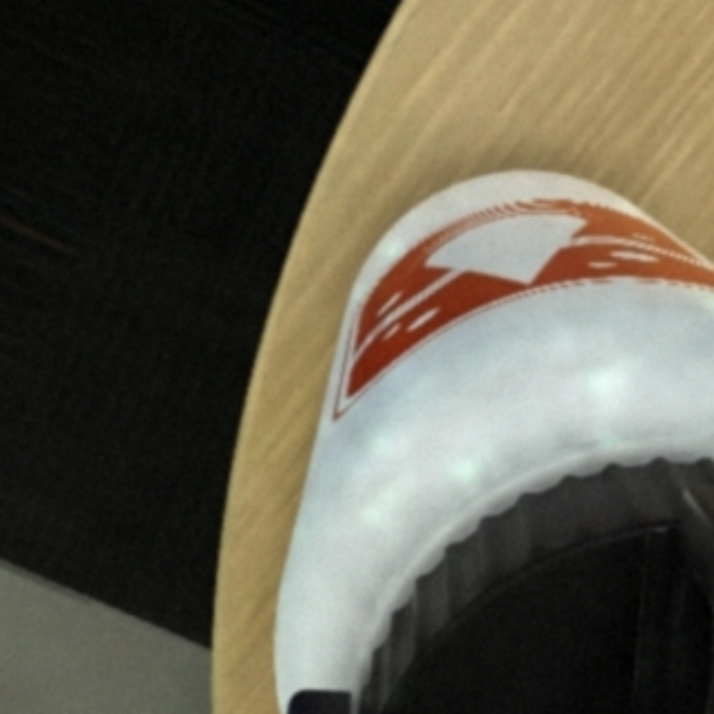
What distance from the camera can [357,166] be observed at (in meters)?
0.37

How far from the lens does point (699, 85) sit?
1.202 ft

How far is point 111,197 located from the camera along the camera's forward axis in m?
1.06

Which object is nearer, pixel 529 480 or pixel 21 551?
pixel 529 480

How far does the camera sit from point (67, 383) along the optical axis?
3.573ft

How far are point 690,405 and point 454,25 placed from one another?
22.3 centimetres

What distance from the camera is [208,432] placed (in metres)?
1.09

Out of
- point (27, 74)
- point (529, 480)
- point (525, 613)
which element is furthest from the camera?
point (27, 74)

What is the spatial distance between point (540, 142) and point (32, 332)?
768 mm

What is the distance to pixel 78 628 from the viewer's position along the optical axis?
3.461 ft

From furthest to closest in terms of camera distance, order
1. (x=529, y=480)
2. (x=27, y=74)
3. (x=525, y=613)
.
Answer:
(x=27, y=74)
(x=529, y=480)
(x=525, y=613)

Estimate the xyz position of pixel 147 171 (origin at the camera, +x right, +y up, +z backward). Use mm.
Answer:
(-149, 132, -1060)

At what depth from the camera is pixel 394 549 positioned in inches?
6.47

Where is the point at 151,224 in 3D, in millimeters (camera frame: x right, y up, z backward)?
(-147, 95, -1066)

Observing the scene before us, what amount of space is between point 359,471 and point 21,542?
0.98 meters

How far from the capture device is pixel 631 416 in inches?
6.31

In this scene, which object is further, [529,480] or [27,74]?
[27,74]

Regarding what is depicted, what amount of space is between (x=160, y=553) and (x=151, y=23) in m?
0.39

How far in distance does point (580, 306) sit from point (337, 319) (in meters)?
0.20

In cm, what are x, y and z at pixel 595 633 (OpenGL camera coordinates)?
(2.2, -2.5, -13.4)

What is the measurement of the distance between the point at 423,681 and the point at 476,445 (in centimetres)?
3.6

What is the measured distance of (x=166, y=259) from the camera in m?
1.07

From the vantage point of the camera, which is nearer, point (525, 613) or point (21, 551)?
point (525, 613)
